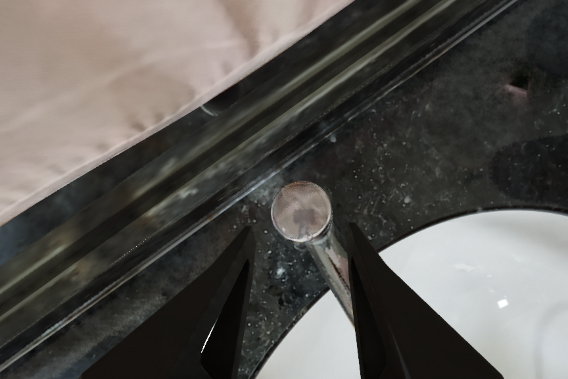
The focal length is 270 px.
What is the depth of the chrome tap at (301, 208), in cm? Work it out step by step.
True size ≈ 3.1 cm
Edges: (301, 181), (301, 244)
Size in pixels = 244 - 181 = 63 px
Depth = focal length * true size / size in pixels = 270 * 3.1 / 63 = 13.3 cm
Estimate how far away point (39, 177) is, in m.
0.074
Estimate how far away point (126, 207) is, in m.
0.149
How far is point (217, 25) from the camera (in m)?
0.065
